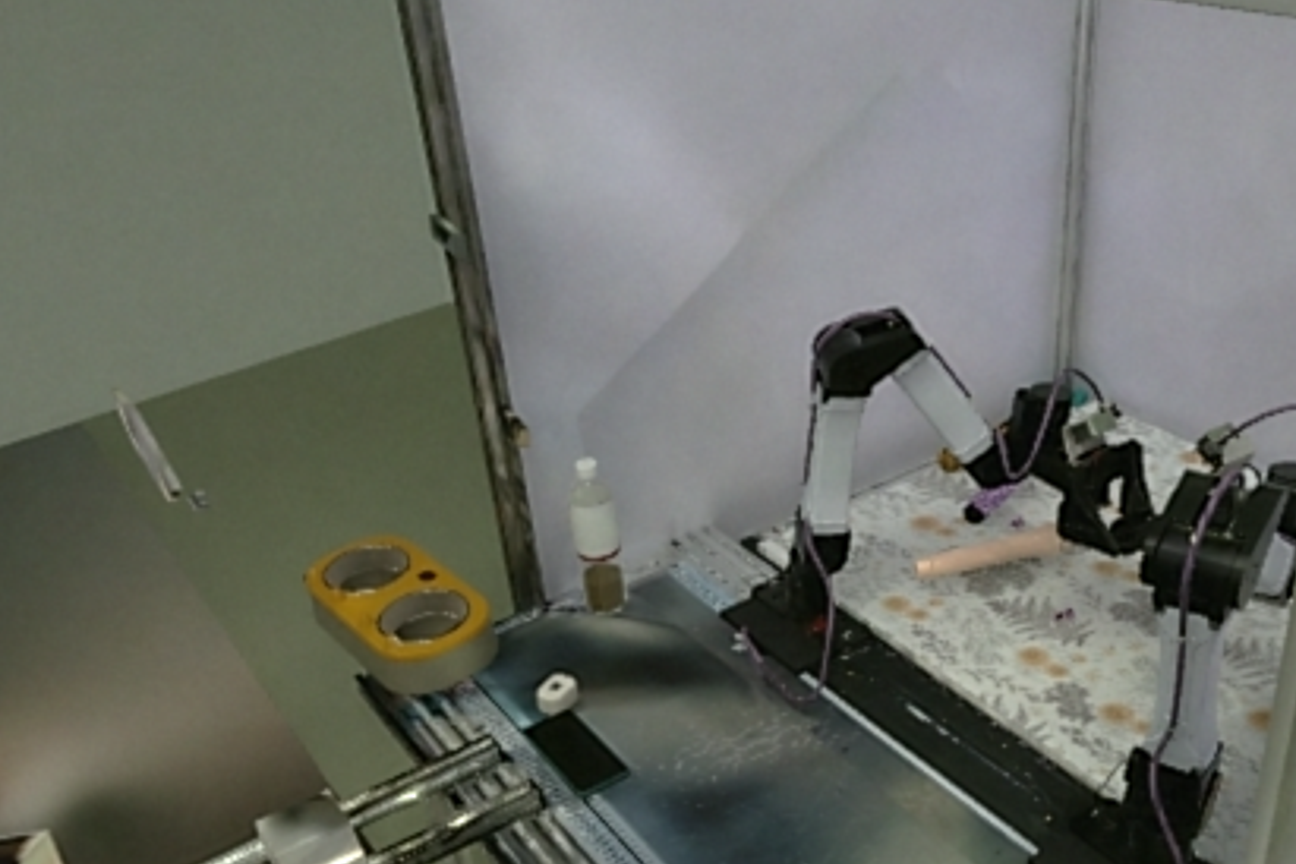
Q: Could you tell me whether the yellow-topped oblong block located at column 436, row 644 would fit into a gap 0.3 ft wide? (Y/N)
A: N.
